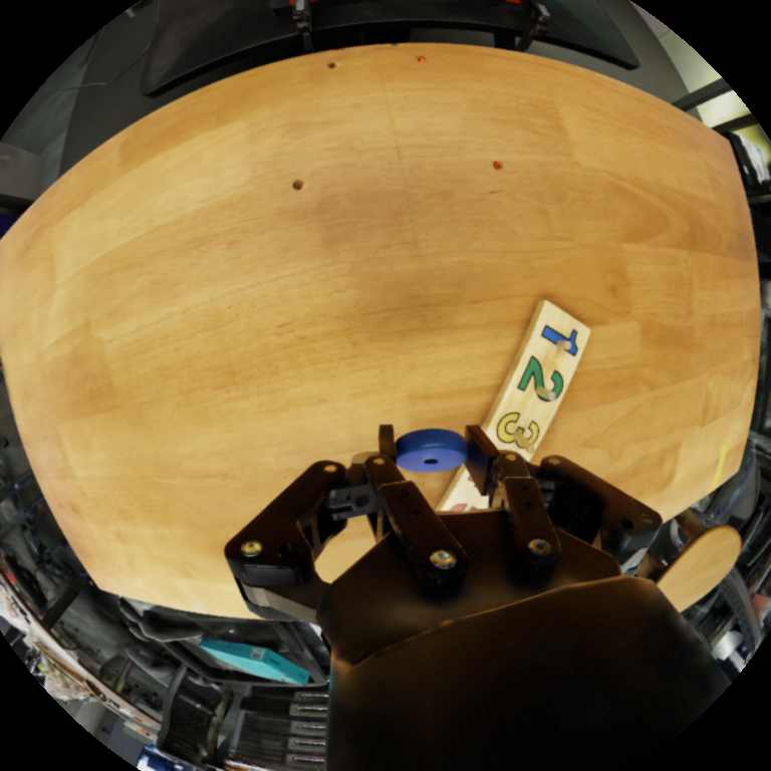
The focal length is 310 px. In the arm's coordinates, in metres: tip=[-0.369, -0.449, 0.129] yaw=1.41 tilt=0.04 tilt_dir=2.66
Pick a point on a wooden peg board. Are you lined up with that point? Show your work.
Wooden peg board: pixel (512, 410)
Spot straight below the gripper: (410, 401)
Error right in the picture ~ 0.081 m
Error up in the picture ~ -0.004 m
Picture right, in the arm's axes = (cos(yaw), sin(yaw)) = (cos(1.41), sin(1.41)) = (0.160, 0.987)
Picture up, in the arm's axes = (-sin(yaw), cos(yaw)) = (-0.987, 0.160)
Move = error right * picture right + error up * picture up = 0.081 * (0.160, 0.987) + (-0.004) * (-0.987, 0.160) = (0.017, 0.079) m
New position = tip + move = (-0.369, -0.449) + (0.017, 0.079) = (-0.352, -0.370) m
Length of the move = sqrt(0.017**2 + 0.079**2) = 0.081 m
Lined up (within 0.02 m)? 0.081 >= 0.02, so no
